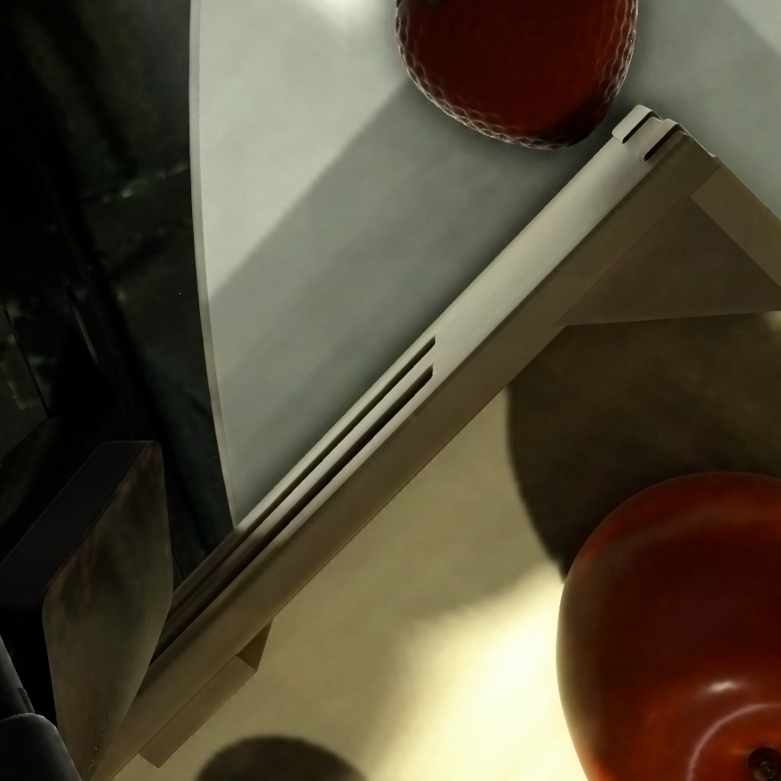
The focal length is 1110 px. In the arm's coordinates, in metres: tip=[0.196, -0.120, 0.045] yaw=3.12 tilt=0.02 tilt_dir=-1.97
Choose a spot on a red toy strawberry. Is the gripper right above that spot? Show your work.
Red toy strawberry: at (566, 42)
Going straight down, the gripper lands at: (475, 351)
Error right in the picture: about 0.016 m
Error up in the picture: about 0.052 m
Picture right, in the arm's axes = (cos(yaw), sin(yaw)) = (cos(3.12), sin(3.12)) = (-1.000, 0.022)
Picture up, in the arm's axes = (-sin(yaw), cos(yaw)) = (-0.022, -1.000)
Move = error right * picture right + error up * picture up = 0.016 * (-1.000, 0.022) + 0.052 * (-0.022, -1.000) = (-0.017, -0.052) m
Goal = tip + move = (0.196, -0.120) + (-0.017, -0.052) = (0.179, -0.172) m
Length of the move = sqrt((-0.017)^2 + (-0.052)^2) = 0.055 m
Lined up (within 0.02 m)? 0.055 >= 0.02, so no
